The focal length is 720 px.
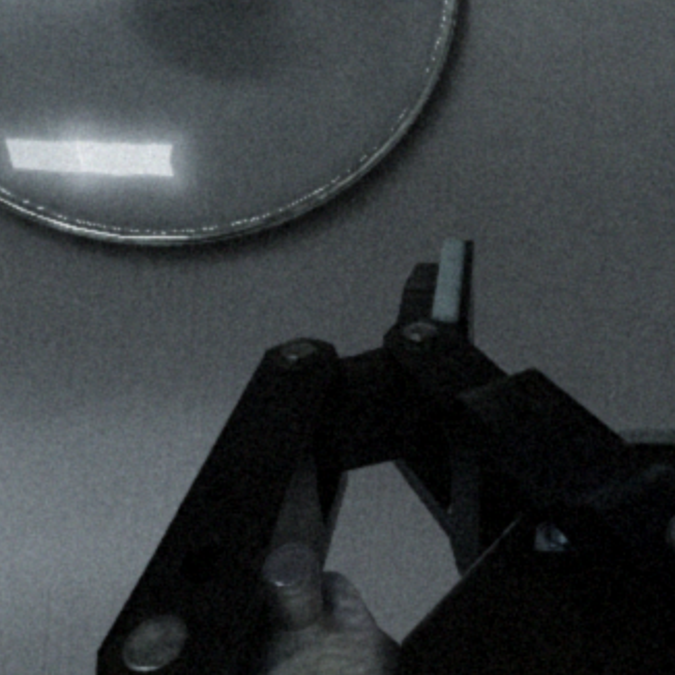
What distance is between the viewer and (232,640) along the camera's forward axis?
0.074m

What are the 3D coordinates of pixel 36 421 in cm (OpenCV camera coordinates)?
(-11.3, 3.0, 31.3)

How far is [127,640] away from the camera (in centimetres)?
7.5

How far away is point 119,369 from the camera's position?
0.312 meters

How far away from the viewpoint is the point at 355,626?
3.11 inches

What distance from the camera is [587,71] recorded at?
0.308 m

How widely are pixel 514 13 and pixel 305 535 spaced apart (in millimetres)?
287

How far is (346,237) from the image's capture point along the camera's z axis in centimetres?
31.0

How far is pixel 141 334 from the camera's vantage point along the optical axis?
0.312m

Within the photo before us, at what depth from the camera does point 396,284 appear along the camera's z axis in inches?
12.17

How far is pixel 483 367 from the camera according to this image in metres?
0.106

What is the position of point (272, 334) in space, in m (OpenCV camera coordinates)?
(-0.024, -0.003, 0.310)

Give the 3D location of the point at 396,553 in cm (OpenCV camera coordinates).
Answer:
(2.8, 8.7, 30.7)
